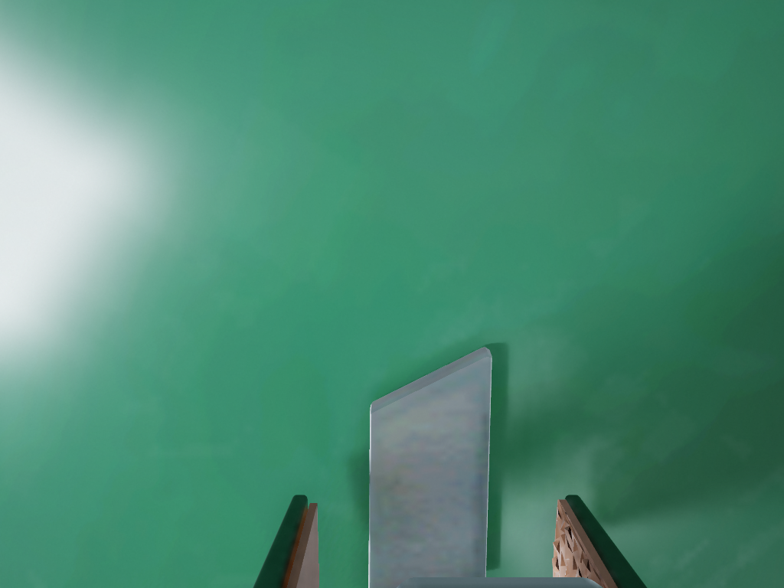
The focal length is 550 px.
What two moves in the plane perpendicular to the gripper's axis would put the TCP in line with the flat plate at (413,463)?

Needs 6 mm left and 19 mm up to point at the flat plate.

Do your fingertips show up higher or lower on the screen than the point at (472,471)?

In the photo, the fingertips appear lower than the point at (472,471).

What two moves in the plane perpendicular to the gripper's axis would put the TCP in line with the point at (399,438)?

Needs 10 mm left and 27 mm up to point at the point at (399,438).

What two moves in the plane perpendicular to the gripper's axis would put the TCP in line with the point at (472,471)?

Needs 10 mm right and 16 mm up to point at the point at (472,471).

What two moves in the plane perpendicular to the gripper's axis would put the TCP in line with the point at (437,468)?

Needs 1 mm right and 17 mm up to point at the point at (437,468).

